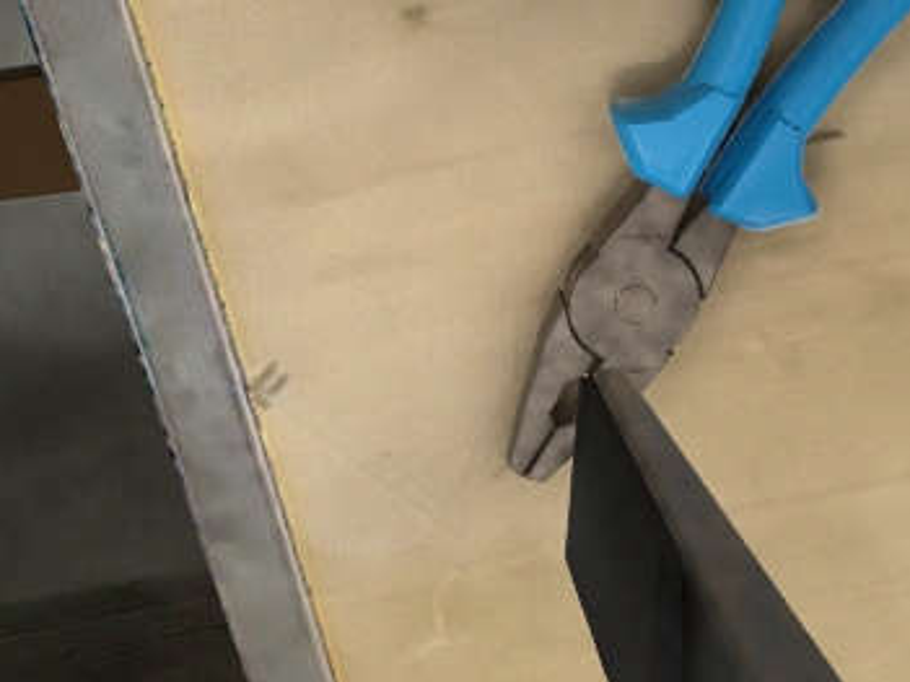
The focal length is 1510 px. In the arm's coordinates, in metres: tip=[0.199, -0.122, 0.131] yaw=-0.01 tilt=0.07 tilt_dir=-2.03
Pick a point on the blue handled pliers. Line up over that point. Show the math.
Blue handled pliers: at (657, 263)
Spot straight below the gripper: (286, 144)
Error right in the picture ≈ 0.085 m
Error up in the picture ≈ -0.024 m
Picture right, in the arm's axes = (cos(yaw), sin(yaw)) = (cos(-0.01), sin(-0.01)) = (1.000, -0.010)
Picture up, in the arm's axes = (-sin(yaw), cos(yaw)) = (0.010, 1.000)
Move = error right · picture right + error up · picture up = 0.085 · (1.000, -0.010) + (-0.024) · (0.010, 1.000) = (0.085, -0.025) m
New position = tip + move = (0.199, -0.122) + (0.085, -0.025) = (0.284, -0.147) m
Distance to move = √(0.085² + (-0.025)²) = 0.089 m
Lined up already (within 0.02 m)? 0.089 ≥ 0.02, so no
